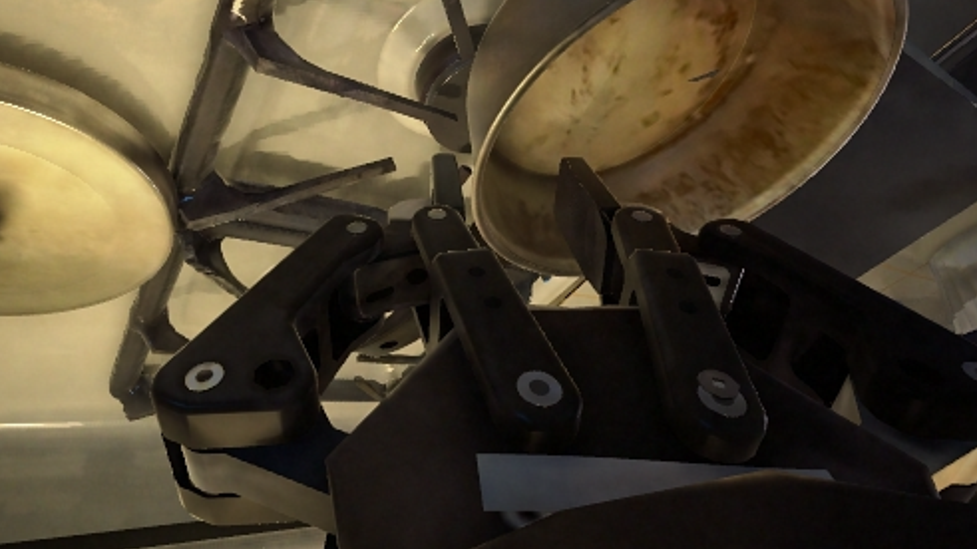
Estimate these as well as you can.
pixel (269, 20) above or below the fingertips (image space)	above
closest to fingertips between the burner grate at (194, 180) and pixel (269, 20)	pixel (269, 20)
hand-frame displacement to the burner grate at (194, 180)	left: 13.7 cm, down: 3.9 cm, forward: 9.0 cm
